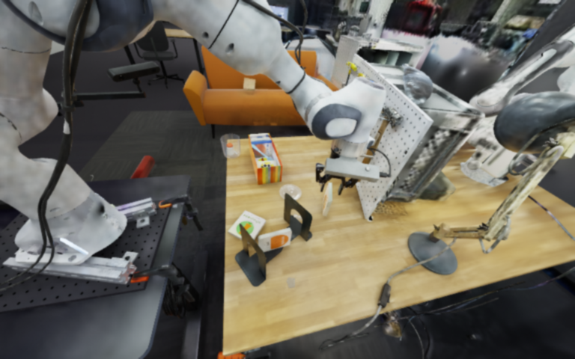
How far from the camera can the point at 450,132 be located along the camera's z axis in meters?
0.585

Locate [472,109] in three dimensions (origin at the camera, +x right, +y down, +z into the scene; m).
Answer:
(0.547, -0.208, 0.557)

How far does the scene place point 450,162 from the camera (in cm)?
106.2

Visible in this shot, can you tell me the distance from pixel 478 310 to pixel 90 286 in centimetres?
194.0

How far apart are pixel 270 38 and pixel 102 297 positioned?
70.7cm

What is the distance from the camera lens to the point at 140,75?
707 millimetres

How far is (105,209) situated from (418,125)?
84.7cm

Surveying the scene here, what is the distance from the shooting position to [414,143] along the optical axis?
1.610 ft

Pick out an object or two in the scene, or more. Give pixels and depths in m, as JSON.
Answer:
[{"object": "black inline switch", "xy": [381, 301], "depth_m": 0.505}, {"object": "white book", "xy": [271, 240], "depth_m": 0.557}, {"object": "desk lamp", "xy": [535, 118], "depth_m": 0.425}, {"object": "black bookend", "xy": [247, 263], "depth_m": 0.567}, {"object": "clear cup", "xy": [233, 138], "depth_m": 0.942}]

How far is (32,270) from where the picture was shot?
48.5 cm

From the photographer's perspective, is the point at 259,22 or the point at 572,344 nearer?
the point at 259,22

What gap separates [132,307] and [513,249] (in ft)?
4.024

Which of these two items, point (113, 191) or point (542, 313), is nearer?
point (113, 191)

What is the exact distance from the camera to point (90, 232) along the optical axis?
1.526 ft

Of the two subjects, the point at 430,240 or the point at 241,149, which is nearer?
the point at 430,240

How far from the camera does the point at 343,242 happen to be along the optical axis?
25.45 inches

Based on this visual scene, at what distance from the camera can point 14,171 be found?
1.051ft

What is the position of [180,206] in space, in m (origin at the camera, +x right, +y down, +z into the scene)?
(-0.399, 0.102, 0.702)
